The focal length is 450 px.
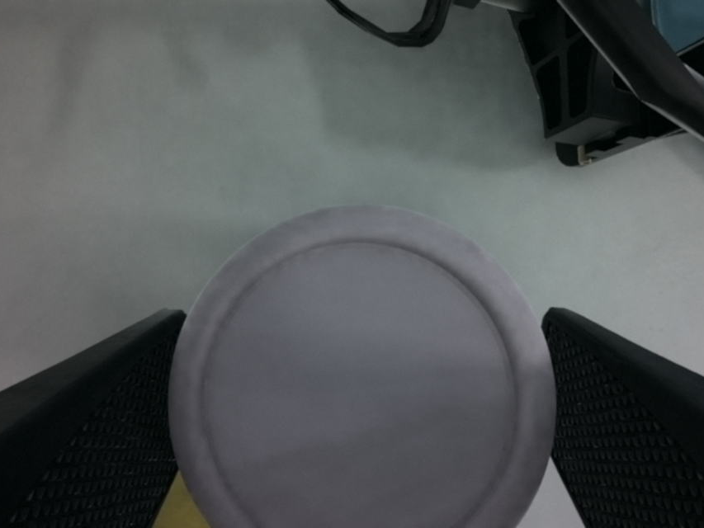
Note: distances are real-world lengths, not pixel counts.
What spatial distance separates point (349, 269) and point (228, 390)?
2.4 cm

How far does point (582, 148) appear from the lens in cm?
15.4

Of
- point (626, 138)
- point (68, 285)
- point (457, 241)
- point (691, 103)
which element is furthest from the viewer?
point (68, 285)

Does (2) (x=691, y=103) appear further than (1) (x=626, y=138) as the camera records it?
No

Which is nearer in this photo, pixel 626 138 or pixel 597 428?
pixel 597 428

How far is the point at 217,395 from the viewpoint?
0.205ft

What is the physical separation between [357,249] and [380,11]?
166 millimetres

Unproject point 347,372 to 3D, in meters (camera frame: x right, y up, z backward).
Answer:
(-0.001, -0.015, -0.061)

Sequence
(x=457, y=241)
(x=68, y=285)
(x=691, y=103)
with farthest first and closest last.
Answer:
(x=68, y=285) → (x=457, y=241) → (x=691, y=103)

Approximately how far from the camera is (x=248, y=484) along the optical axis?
6.1cm

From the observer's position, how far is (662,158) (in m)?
0.180

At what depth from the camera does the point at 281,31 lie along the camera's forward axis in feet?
0.631

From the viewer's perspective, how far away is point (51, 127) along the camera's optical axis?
19.2 cm

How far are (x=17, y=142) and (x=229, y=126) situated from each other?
91mm

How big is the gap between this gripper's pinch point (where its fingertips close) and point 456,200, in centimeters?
11.2

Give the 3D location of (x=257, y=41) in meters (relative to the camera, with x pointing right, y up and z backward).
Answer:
(-0.040, 0.095, -0.192)

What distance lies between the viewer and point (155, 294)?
0.601 ft

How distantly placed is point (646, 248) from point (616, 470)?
146 mm

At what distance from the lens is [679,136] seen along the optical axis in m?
0.180

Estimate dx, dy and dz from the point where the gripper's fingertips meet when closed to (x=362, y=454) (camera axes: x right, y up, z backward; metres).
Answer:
(-0.001, -0.009, 0.026)

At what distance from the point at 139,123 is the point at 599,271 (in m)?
0.199

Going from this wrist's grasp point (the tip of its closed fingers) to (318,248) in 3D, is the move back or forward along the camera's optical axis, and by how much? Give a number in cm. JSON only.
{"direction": "back", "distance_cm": 2.2}

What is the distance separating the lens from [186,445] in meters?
0.061

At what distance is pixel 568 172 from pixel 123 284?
0.187 metres

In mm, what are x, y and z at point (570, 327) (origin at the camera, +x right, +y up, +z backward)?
(35, -10, -71)

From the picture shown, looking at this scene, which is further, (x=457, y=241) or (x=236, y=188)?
(x=236, y=188)

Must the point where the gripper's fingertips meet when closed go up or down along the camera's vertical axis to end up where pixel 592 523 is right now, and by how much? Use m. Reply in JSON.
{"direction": "down", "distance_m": 0.022}
